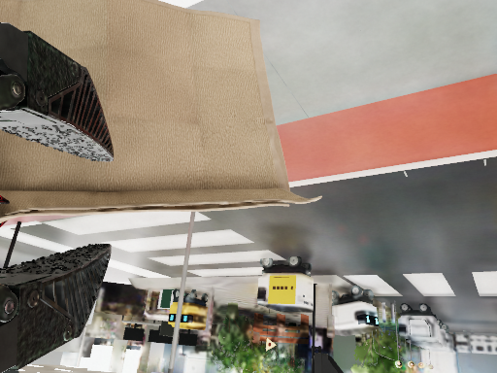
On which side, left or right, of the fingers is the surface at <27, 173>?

Left!

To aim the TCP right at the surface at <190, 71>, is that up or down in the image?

Head up to aim at the surface at <190, 71>.

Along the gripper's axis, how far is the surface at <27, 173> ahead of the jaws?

Approximately 16.9 cm.

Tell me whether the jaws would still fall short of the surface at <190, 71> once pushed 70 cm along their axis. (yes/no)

No.

